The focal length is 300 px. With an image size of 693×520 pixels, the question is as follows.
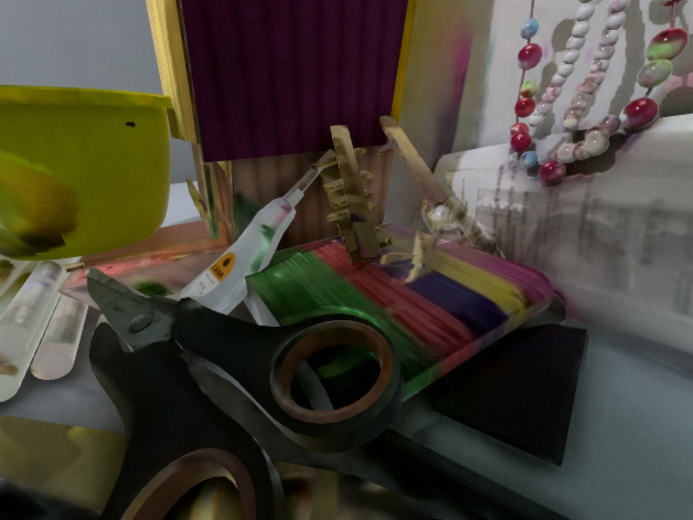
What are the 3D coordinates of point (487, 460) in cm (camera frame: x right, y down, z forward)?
(3.5, 5.0, 7.6)

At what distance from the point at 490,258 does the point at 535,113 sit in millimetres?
60

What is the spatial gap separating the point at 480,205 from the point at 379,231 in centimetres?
5.3

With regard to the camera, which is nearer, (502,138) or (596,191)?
(596,191)

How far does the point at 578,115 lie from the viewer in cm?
10.7

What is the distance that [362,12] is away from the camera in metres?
0.12

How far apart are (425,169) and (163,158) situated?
15.0 cm

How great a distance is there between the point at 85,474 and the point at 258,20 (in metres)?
0.14

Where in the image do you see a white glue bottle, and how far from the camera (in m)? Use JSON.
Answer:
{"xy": [217, 285], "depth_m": 0.124}

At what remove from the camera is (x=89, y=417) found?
0.09 metres

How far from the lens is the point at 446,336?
8.9 centimetres

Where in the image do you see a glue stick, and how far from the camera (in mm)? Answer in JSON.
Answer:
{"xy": [20, 330], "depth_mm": 104}

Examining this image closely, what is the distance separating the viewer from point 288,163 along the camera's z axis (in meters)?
0.14

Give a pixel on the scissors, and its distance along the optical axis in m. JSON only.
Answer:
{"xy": [169, 406], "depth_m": 0.066}

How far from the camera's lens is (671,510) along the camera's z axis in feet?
0.21

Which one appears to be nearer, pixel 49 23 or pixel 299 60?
pixel 299 60

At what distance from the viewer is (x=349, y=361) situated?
7.8 cm

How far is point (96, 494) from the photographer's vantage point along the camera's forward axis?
6.2 cm

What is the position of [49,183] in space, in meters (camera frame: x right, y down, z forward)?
(-0.130, -0.033, 0.133)

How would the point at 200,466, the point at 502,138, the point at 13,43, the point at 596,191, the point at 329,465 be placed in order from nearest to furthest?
the point at 200,466, the point at 329,465, the point at 596,191, the point at 502,138, the point at 13,43

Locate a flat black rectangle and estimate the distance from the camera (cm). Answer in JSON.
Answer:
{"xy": [536, 363], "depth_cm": 10.1}
